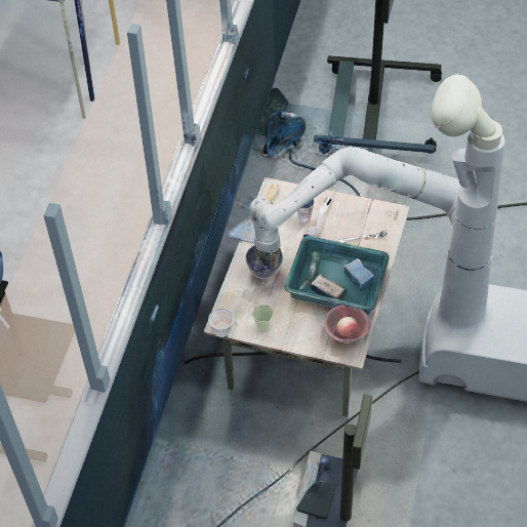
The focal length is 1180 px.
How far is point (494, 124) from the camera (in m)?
3.707
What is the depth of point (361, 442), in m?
3.659
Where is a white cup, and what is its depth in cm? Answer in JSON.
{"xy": [217, 320], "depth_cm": 432.5}
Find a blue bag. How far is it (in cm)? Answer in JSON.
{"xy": [279, 128], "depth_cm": 542.0}
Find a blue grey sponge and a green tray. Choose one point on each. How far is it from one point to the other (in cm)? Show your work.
Blue grey sponge: at (364, 278), depth: about 438.3 cm
Green tray: at (333, 266), depth: about 446.9 cm
Offset in the image plane: about 12.0 cm
Depth offset = 446.9 - 438.3 = 8.6 cm
Straight-line distance = sqrt(offset in the image plane^2 + depth offset^2) = sqrt(12.0^2 + 8.6^2) = 14.8 cm
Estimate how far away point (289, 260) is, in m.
4.494
